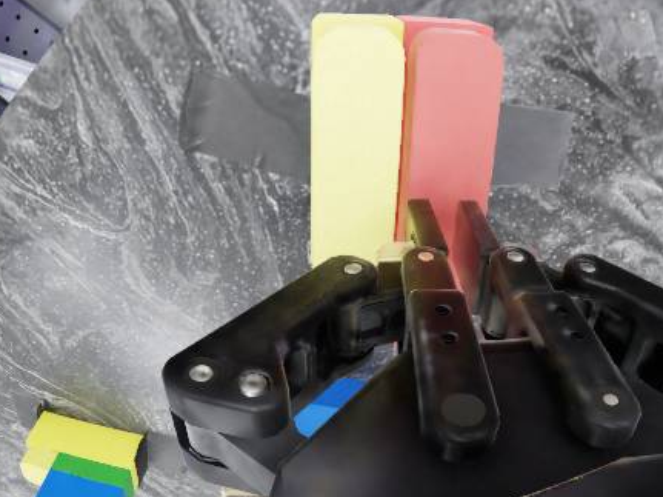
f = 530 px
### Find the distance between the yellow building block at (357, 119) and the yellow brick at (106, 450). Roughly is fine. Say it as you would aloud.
thirty-six centimetres

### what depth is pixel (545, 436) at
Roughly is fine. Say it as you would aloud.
eight centimetres

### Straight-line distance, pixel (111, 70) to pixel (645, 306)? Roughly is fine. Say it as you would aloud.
twenty-eight centimetres

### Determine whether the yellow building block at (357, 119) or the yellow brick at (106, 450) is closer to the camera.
the yellow building block

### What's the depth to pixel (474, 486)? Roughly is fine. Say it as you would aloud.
seven centimetres

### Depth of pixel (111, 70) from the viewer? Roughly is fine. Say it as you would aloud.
twenty-seven centimetres

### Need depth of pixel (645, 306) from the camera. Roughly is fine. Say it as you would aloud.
eleven centimetres

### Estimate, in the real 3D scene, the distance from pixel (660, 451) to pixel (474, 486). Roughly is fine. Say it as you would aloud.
three centimetres

